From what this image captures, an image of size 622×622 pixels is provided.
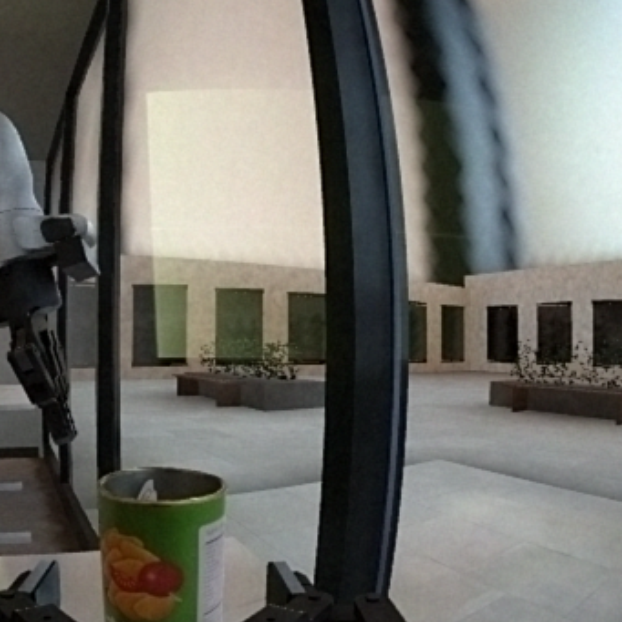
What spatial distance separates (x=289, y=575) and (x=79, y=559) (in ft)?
1.666

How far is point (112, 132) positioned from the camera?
168.4 cm

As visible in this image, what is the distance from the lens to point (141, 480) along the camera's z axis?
0.261m

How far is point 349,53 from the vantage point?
1.787 ft

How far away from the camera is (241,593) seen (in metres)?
0.491

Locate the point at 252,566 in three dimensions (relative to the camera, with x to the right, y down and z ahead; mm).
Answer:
(-61, 321, 568)

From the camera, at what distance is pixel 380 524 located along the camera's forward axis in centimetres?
52.4

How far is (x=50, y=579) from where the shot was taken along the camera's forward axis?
0.144 m

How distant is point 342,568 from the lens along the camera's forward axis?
19.36 inches

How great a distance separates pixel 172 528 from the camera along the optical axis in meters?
0.204

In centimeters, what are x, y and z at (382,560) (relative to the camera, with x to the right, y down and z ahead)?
(9.5, 27.8, 51.9)

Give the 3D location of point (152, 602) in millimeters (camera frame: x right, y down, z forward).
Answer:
(-69, 140, 199)

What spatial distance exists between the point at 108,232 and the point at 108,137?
0.377m

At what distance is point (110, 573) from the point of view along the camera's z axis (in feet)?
0.674
